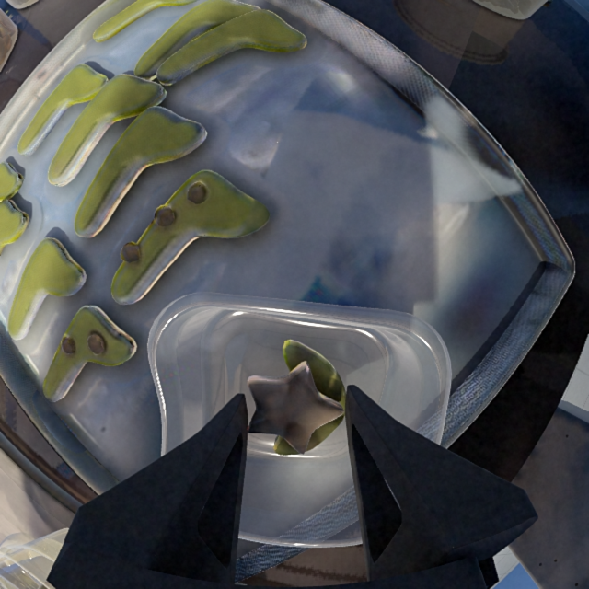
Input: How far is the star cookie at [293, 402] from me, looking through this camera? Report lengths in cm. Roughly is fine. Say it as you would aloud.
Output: Ten centimetres
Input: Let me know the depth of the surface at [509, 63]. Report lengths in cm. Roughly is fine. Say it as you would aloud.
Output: Eleven centimetres
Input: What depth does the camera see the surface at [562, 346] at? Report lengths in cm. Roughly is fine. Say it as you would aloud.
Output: Twelve centimetres
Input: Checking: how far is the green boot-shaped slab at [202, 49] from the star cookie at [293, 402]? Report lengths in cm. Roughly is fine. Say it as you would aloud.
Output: Sixteen centimetres
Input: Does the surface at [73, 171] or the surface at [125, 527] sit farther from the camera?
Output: The surface at [73, 171]
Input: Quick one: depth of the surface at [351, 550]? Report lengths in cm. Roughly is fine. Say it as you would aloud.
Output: Thirteen centimetres
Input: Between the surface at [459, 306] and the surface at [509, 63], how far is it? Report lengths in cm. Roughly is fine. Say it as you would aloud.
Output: Sixteen centimetres
